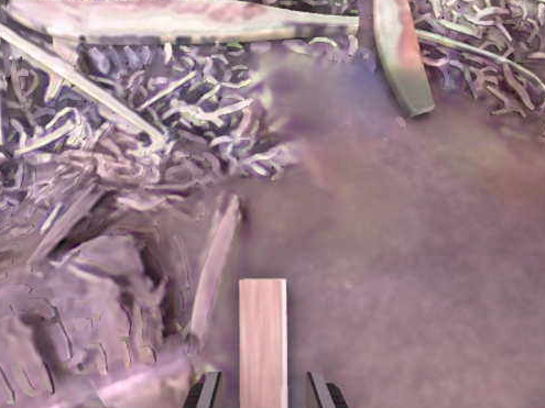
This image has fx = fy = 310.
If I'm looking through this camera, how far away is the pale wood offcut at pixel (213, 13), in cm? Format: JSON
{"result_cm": 23.1}
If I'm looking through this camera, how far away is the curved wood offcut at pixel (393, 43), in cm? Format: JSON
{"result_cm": 21.5}
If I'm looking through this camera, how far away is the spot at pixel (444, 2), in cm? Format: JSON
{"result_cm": 23.3}
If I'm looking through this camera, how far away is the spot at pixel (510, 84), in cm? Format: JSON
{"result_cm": 20.8}
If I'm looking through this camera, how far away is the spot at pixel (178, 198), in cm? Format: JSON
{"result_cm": 21.2}
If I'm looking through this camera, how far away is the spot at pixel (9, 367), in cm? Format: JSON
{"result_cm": 15.8}
